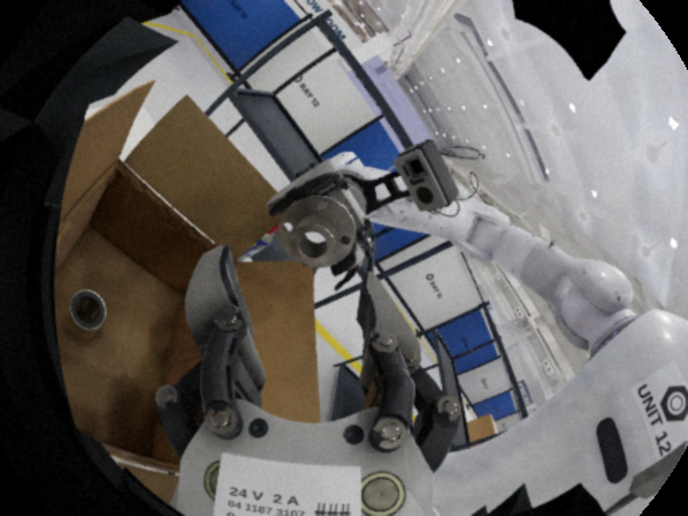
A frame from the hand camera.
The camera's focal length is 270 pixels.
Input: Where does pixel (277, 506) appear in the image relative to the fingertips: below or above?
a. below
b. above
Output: a.
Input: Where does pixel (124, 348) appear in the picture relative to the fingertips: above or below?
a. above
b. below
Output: b.
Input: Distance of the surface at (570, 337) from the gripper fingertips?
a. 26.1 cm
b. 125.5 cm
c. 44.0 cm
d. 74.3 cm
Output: c.
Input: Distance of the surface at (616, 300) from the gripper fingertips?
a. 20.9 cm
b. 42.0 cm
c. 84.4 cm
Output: b.
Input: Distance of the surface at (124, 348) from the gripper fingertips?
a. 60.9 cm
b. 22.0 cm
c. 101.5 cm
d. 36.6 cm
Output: d.
